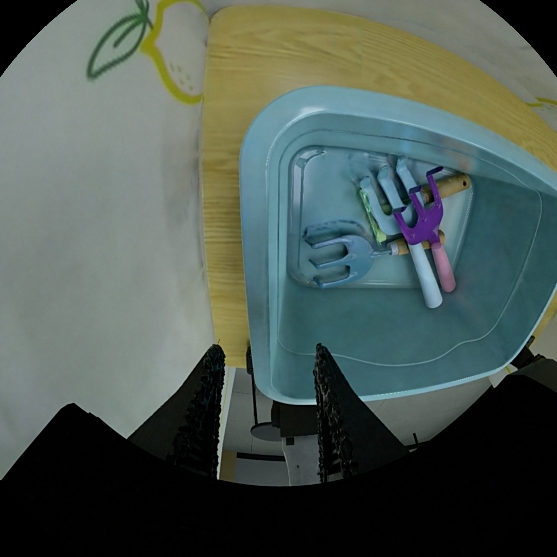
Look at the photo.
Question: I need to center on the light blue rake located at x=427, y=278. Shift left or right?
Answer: right

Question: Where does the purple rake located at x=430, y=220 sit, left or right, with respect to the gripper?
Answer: right

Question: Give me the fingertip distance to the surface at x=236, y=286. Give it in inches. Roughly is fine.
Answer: 9 inches

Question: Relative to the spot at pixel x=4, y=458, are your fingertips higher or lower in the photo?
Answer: higher

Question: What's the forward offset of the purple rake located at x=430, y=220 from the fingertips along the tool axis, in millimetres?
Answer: 165 millimetres

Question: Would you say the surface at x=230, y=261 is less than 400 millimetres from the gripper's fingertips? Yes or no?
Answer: yes

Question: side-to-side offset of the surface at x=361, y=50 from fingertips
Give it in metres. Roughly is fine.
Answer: right 0.10 metres

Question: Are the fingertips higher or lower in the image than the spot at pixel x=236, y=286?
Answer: lower

